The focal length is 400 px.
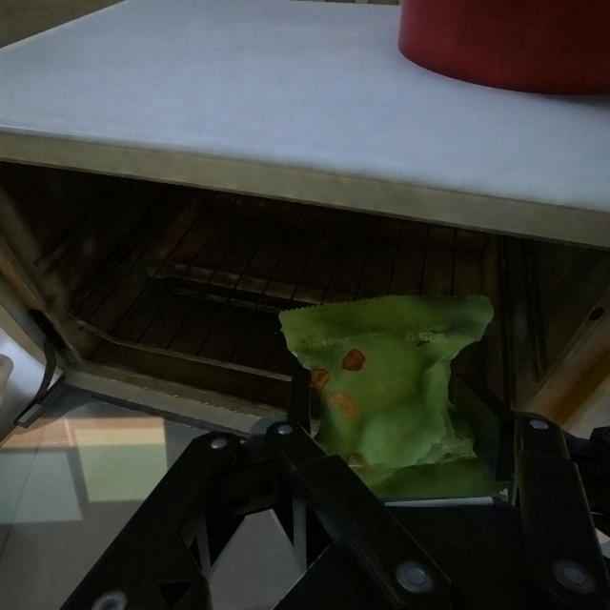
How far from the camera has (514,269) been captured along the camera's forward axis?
25.2 centimetres

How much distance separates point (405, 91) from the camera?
0.507 feet

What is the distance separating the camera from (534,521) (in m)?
0.07

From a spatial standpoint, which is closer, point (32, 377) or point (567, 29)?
point (567, 29)

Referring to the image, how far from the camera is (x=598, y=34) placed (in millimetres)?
136

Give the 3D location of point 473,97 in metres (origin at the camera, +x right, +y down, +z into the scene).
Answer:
(0.063, -0.077, 0.150)

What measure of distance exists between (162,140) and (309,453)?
0.11 m

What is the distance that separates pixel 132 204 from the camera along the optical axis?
295mm

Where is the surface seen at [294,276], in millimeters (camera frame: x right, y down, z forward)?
(-9, -24, 336)

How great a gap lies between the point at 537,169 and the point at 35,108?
0.17m

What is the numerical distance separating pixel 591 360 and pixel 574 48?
110mm

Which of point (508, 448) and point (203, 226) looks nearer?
point (508, 448)

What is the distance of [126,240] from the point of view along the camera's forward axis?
0.29 metres

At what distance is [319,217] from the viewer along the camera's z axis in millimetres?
372

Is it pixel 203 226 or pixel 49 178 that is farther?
pixel 203 226

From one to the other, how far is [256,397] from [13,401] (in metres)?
0.19

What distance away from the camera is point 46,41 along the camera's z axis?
0.694ft

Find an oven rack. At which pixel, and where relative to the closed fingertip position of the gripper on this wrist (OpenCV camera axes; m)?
(125,249), offset (-0.163, -0.077, 0.126)
